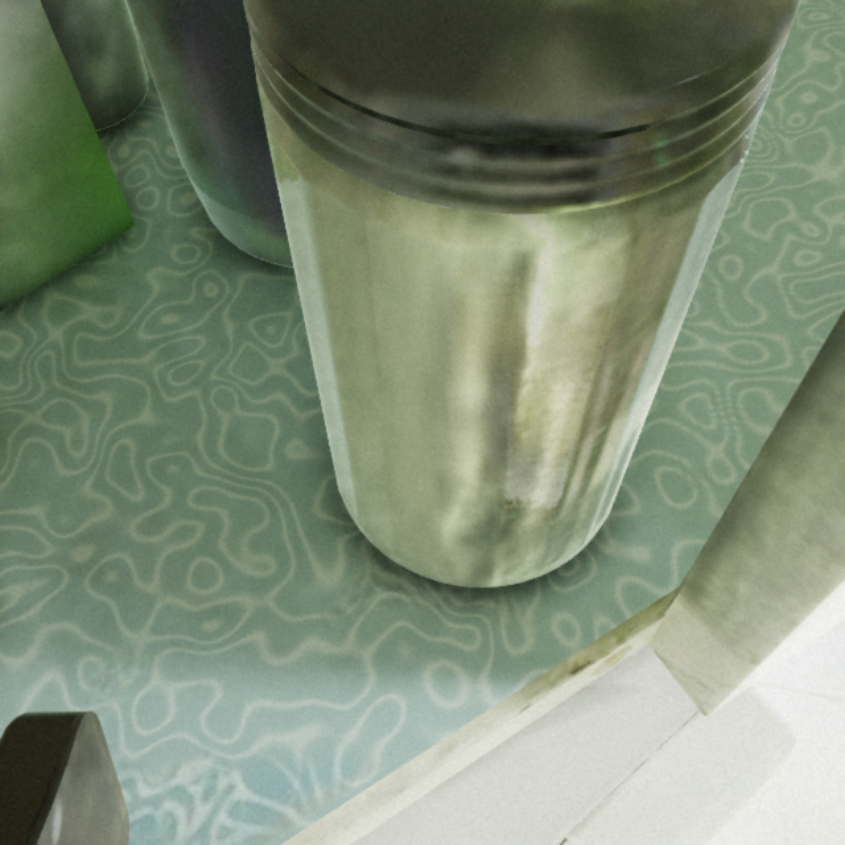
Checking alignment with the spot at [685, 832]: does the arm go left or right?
right
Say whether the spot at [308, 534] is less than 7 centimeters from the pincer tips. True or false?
false
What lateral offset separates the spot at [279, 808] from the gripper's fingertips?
3.8 centimeters left
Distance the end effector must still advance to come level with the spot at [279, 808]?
4.1 centimeters
